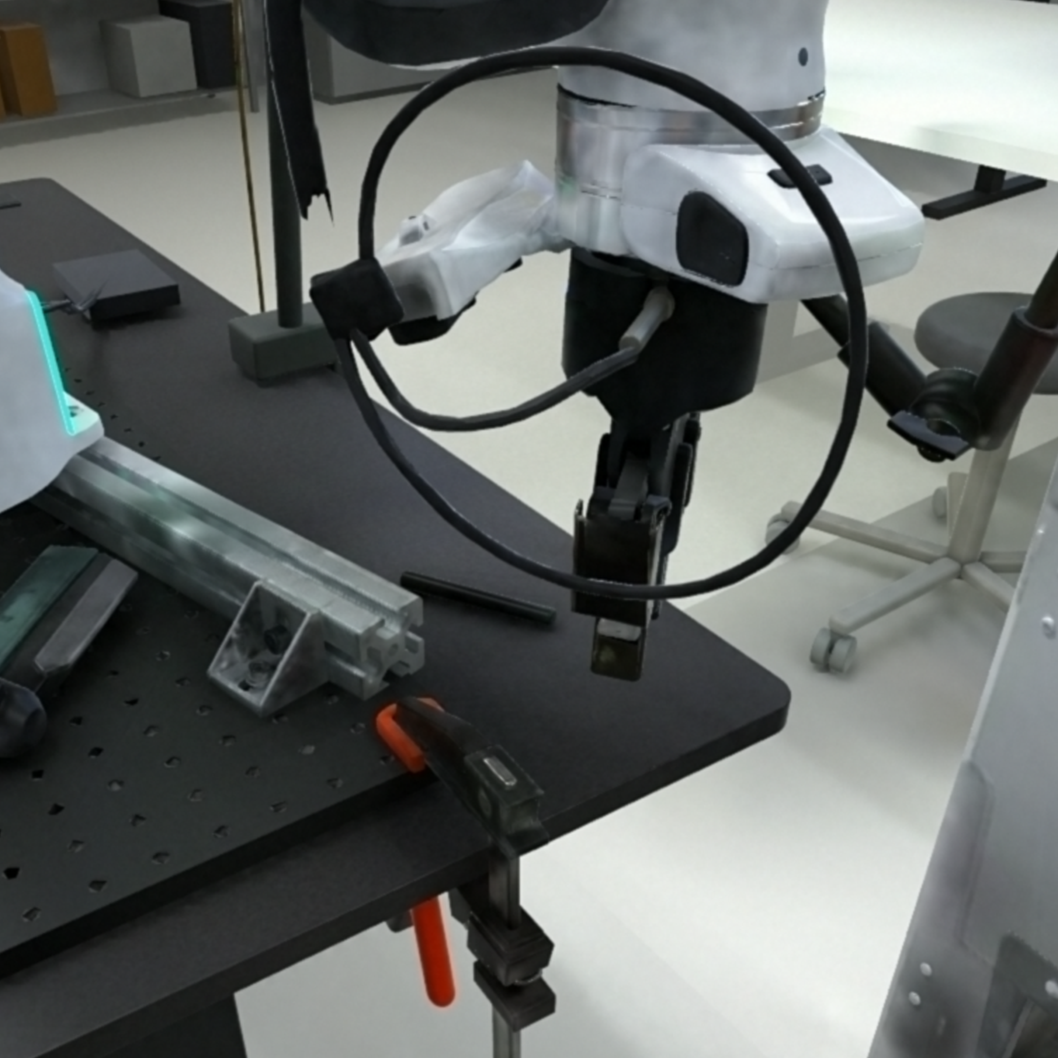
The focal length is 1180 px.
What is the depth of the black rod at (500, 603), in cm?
65.2
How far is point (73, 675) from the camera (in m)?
0.555
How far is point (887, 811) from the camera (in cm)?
157.6
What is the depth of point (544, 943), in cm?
48.2
